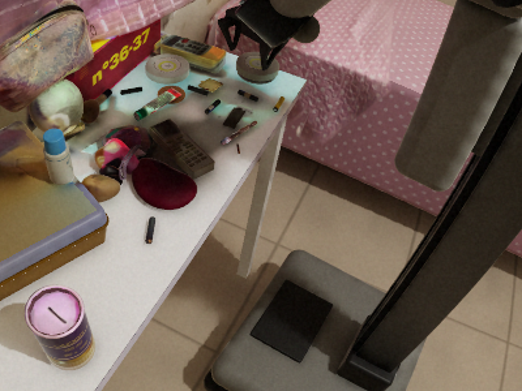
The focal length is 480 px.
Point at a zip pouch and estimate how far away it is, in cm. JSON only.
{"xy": [68, 51], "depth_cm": 73.4}
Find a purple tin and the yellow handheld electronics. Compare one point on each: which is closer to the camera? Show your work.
Purple tin: pixel (72, 346), depth ≈ 50.2 cm
Yellow handheld electronics: pixel (206, 55), depth ≈ 98.8 cm
Compare the depths: 50.2 < 98.8
Closer: purple tin
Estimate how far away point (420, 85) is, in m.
1.299
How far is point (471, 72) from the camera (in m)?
0.491
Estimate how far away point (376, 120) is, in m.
1.405
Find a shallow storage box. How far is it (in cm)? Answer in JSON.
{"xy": [1, 287], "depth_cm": 58.0}
